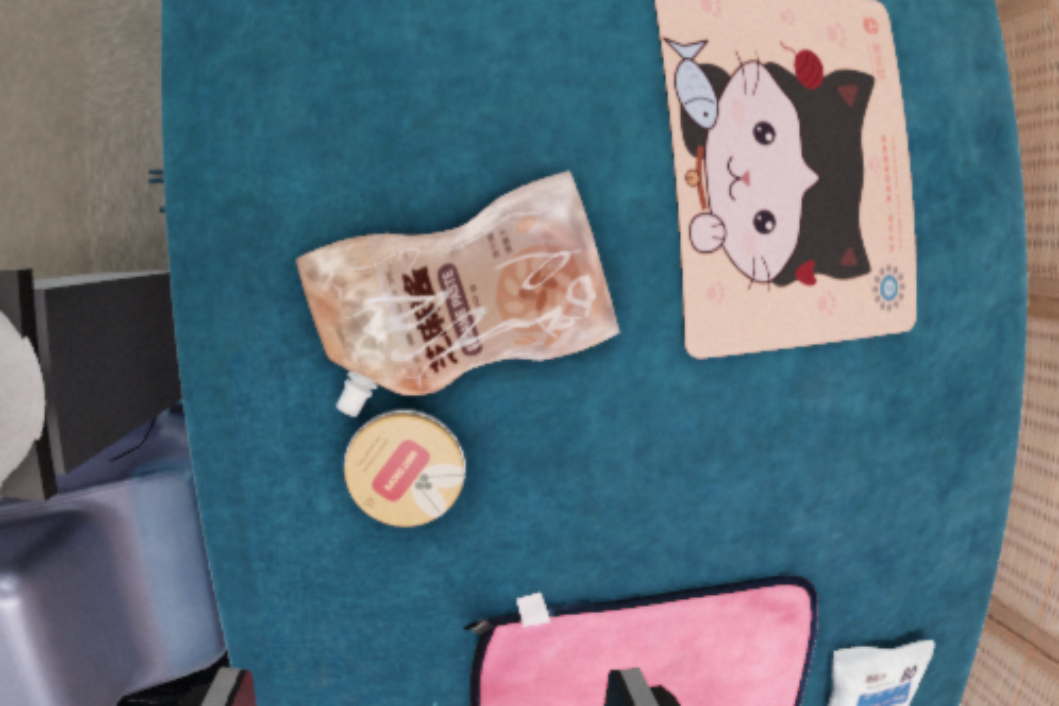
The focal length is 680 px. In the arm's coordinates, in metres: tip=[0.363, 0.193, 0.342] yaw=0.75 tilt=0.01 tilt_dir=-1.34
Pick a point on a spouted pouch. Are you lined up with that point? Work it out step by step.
Spouted pouch: at (354, 296)
Going straight down, the gripper lands at: (432, 410)
Offset right in the picture ≈ -0.047 m
Offset up in the picture ≈ 0.077 m
Picture right, in the arm's axes = (cos(yaw), sin(yaw)) = (cos(0.75), sin(0.75)) = (0.732, 0.682)
Picture up, in the arm's axes = (-sin(yaw), cos(yaw)) = (-0.682, 0.732)
Move = offset right × picture right + offset up × picture up = -0.047 × (0.732, 0.682) + 0.077 × (-0.682, 0.732) = (-0.087, 0.024) m
New position = tip + move = (0.363, 0.193) + (-0.087, 0.024) = (0.276, 0.217) m
Length of the move = √((-0.087)² + 0.024²) = 0.090 m
Lined up (within 0.02 m)? 0.090 ≥ 0.02, so no
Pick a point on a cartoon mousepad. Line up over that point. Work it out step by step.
Cartoon mousepad: at (789, 205)
Going straight down, the gripper lands at: (432, 410)
Offset right in the picture ≈ 0.248 m
Offset up in the picture ≈ 0.137 m
Picture right, in the arm's axes = (cos(yaw), sin(yaw)) = (cos(0.75), sin(0.75)) = (0.732, 0.682)
Picture up, in the arm's axes = (-sin(yaw), cos(yaw)) = (-0.682, 0.732)
Move = offset right × picture right + offset up × picture up = 0.248 × (0.732, 0.682) + 0.137 × (-0.682, 0.732) = (0.088, 0.269) m
New position = tip + move = (0.363, 0.193) + (0.088, 0.269) = (0.451, 0.462) m
Length of the move = √(0.088² + 0.269²) = 0.283 m
Lined up before moving (within 0.02 m)? 0.283 ≥ 0.02, so no
